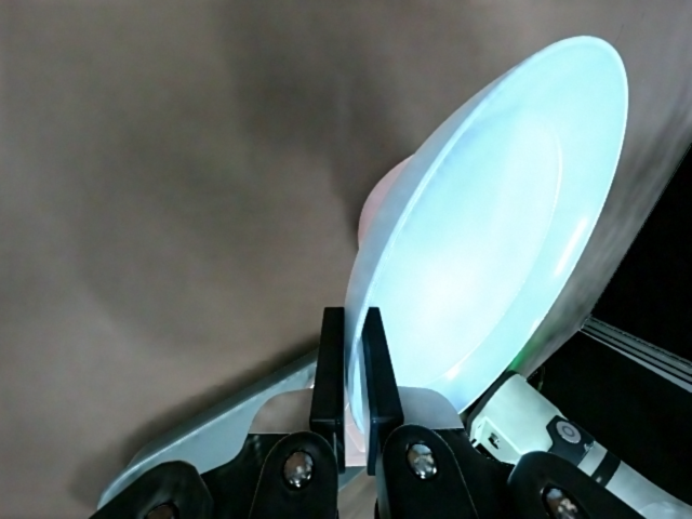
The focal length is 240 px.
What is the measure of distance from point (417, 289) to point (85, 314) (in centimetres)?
15.4

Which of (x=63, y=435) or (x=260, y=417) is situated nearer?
(x=260, y=417)

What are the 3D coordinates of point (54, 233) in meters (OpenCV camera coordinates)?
(-0.117, -0.011, 0.095)

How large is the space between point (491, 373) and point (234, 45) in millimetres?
240

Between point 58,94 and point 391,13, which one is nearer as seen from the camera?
point 58,94

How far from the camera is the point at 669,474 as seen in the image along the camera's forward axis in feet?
1.840

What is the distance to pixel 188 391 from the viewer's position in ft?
0.507

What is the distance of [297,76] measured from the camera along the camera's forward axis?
0.377ft

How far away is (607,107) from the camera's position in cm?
10.3

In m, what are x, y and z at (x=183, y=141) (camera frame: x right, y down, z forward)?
(-0.071, -0.052, 0.103)

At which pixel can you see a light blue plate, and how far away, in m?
[504, 170], 0.103 m

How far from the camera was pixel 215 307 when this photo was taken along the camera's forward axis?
0.462ft

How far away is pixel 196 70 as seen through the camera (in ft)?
0.317

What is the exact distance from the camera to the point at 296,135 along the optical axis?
0.126m

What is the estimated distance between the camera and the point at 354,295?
0.068 metres

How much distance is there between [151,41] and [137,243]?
8.1 centimetres

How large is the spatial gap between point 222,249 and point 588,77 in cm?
17.5

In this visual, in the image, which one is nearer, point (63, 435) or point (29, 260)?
point (29, 260)
